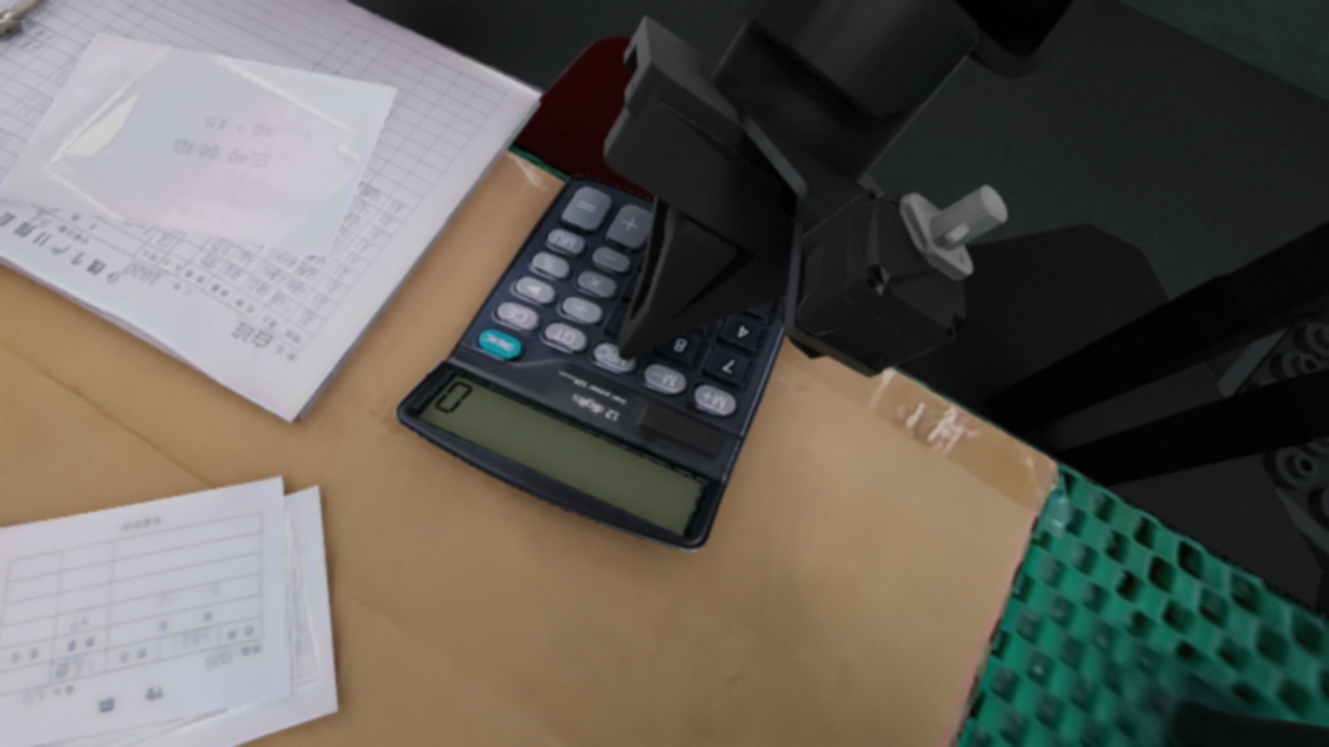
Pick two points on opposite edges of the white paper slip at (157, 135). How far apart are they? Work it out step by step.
Real size ≈ 14.9 cm
Endpoints: (45, 115), (363, 173)
Size in the image = √((363 - 45)² + (173 - 115)²) = 323 px
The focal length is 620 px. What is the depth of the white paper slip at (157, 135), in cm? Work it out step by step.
Distance from the camera = focal length × real size / size in the image = 620 × 14.9 / 323 = 28.6 cm
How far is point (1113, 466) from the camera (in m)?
0.654
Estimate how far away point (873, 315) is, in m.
0.115
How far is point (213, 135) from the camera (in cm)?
28.8
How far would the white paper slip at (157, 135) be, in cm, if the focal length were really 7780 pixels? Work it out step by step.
Distance from the camera = focal length × real size / size in the image = 7780 × 14.9 / 323 = 358.9 cm
